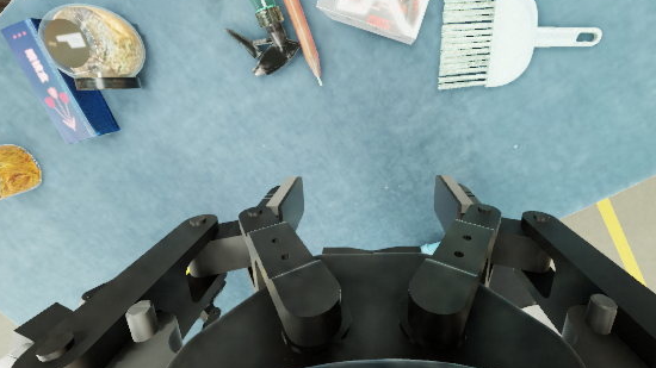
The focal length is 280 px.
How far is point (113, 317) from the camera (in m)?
0.06
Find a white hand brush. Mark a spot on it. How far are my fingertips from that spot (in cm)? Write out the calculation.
Where the fingertips would meet: pixel (369, 192), depth ≈ 15.4 cm
White hand brush: pixel (523, 20), depth ≈ 33.9 cm
Forward = object depth − fingertip depth = 33.9 − 15.4 = 18.5 cm
Right of the fingertips ≈ 18.7 cm
Down from the fingertips ≈ -18.3 cm
Total distance = √(forward² + right² + down²) = √(18.5² + 18.7² + (-18.3)²) = 32.0 cm
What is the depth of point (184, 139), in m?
0.43
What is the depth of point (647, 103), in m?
0.37
